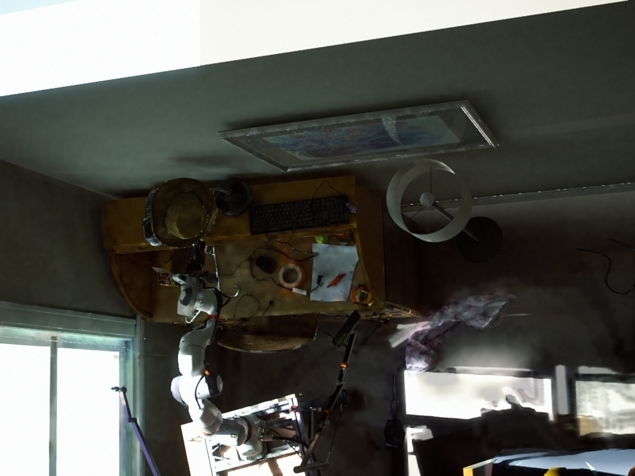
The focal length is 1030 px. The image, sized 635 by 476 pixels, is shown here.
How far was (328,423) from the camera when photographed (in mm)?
4493

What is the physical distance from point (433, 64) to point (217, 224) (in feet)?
5.684

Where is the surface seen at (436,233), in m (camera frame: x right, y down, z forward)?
(0.489, -0.017, 4.232)

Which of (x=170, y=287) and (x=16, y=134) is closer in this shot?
(x=16, y=134)

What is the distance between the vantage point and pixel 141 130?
3.840 meters

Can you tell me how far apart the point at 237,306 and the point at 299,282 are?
357 mm

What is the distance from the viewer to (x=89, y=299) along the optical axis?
4.753m

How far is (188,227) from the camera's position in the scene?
168.12 inches

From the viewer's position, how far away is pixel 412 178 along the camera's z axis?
4.479 m

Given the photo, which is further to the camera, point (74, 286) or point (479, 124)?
point (74, 286)

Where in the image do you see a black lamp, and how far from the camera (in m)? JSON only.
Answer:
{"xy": [226, 191], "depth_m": 4.510}

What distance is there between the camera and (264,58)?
309.6 centimetres

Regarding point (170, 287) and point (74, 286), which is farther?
point (170, 287)

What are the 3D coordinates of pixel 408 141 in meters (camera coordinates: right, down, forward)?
(0.360, -0.380, 4.043)

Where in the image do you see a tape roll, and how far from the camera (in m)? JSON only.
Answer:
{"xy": [281, 276], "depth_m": 4.918}

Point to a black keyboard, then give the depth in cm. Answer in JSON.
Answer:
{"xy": [337, 215], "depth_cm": 444.5}

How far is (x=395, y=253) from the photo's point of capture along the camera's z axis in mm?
5023

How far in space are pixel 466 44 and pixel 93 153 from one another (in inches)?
69.48

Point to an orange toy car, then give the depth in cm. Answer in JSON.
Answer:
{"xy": [360, 297], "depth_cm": 479.3}

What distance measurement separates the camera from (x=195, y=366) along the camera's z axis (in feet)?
13.963

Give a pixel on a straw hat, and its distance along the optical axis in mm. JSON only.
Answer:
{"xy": [185, 215], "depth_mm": 4244}

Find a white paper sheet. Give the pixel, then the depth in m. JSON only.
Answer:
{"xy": [335, 262], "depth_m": 4.884}

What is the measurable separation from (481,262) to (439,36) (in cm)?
256.5
